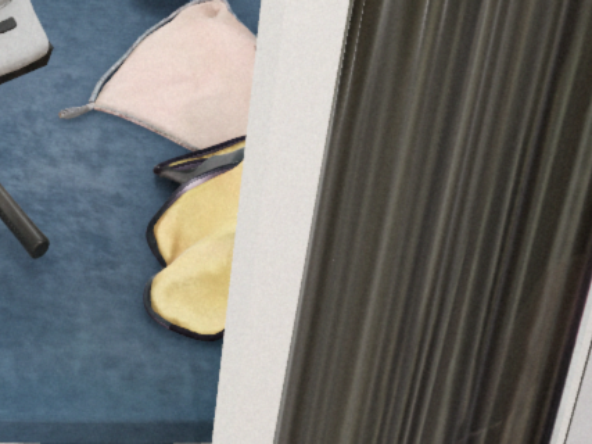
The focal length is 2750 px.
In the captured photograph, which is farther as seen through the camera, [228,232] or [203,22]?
[203,22]

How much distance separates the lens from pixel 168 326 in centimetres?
236.0

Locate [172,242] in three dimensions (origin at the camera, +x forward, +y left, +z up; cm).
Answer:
(243.3, 10.9, -1.8)

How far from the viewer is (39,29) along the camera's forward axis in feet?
7.451

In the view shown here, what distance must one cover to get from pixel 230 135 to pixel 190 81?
7.7cm

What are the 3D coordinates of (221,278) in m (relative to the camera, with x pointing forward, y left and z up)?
(2.387, 0.065, -0.049)

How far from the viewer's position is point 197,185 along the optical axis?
2453mm

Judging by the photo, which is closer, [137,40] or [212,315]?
[212,315]

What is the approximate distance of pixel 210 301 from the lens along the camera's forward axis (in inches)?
93.42

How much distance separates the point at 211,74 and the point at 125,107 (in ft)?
0.287

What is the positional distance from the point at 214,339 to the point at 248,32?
1.369ft

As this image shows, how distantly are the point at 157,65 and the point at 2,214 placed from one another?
0.305 meters

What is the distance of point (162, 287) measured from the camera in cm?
237.0

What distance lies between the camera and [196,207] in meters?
2.449

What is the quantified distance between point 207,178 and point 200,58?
7.65 inches

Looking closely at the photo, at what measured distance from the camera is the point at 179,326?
2.360 meters

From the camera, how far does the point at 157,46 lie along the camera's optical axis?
262.0 cm

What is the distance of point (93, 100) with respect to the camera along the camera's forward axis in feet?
8.420

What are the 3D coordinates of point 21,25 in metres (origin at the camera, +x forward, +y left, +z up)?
(2.264, 0.226, 0.161)

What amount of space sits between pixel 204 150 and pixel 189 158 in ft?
0.054

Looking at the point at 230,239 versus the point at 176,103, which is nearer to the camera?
the point at 230,239
